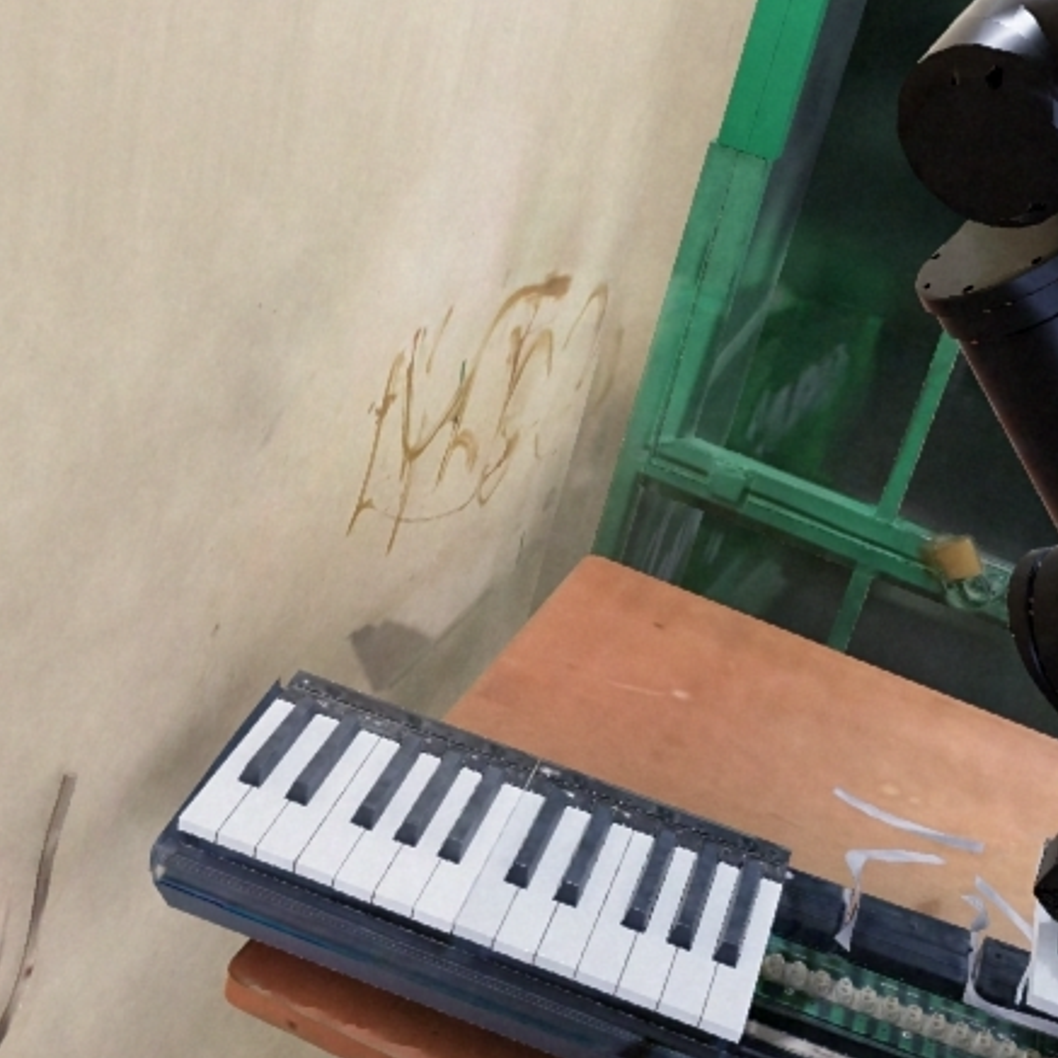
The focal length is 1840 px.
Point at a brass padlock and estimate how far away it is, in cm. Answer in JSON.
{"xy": [959, 550], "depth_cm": 149.3}
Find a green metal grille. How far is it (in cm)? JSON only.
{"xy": [742, 146], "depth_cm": 144.2}
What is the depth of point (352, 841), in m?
1.05
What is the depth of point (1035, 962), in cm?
103.8
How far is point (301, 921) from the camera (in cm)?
102.9
